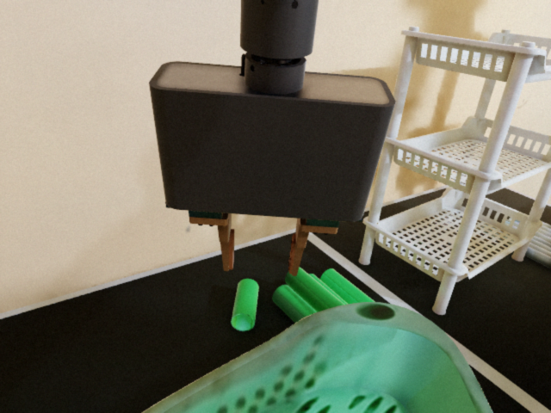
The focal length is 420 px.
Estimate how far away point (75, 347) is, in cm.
49.4
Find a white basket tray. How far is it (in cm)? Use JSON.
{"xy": [453, 52], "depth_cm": 62.2}
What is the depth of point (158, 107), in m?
0.240
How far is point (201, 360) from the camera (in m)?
0.491
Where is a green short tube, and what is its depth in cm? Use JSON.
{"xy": [247, 308], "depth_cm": 53.4}
